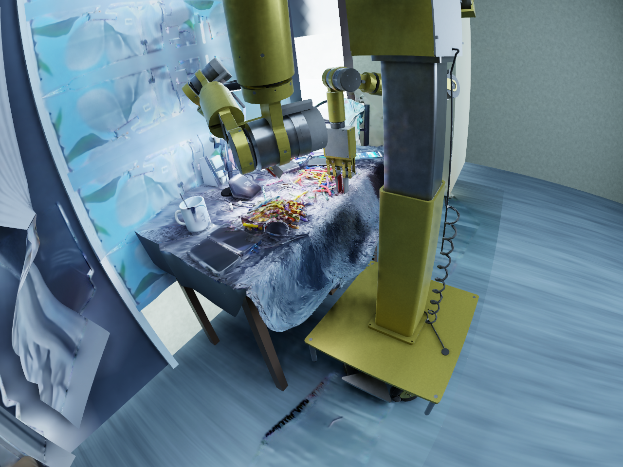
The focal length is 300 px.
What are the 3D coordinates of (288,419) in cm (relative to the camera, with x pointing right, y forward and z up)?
(-8.8, 100.5, -71.1)

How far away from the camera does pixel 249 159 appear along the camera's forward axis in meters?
0.42

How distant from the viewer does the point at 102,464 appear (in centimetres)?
78.2

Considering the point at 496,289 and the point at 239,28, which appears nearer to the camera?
the point at 239,28

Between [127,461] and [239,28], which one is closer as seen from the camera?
[239,28]

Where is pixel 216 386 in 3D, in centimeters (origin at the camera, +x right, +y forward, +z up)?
(-40.7, 114.1, -66.0)

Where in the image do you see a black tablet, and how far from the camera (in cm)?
[219, 257], 72.4 cm

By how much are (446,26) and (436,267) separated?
1.38m

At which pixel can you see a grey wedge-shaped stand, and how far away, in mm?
(215, 161), 1103 mm

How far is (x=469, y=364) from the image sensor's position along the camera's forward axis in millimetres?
1081

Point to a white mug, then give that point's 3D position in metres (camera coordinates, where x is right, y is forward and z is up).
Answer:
(196, 221), at (-0.334, 0.835, 0.035)

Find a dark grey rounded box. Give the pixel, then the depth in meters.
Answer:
[237, 183], 0.978 meters

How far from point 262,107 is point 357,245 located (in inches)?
22.30

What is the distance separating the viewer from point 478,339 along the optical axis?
1175 mm

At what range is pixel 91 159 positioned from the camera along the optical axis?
0.75 meters

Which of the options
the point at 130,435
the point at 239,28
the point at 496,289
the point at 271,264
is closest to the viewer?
the point at 239,28

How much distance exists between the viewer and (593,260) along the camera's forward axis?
1.40m

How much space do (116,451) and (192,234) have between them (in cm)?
102.5

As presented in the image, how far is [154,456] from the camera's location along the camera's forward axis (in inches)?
33.61

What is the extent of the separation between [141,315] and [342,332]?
781mm

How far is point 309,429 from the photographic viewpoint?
37.83 inches
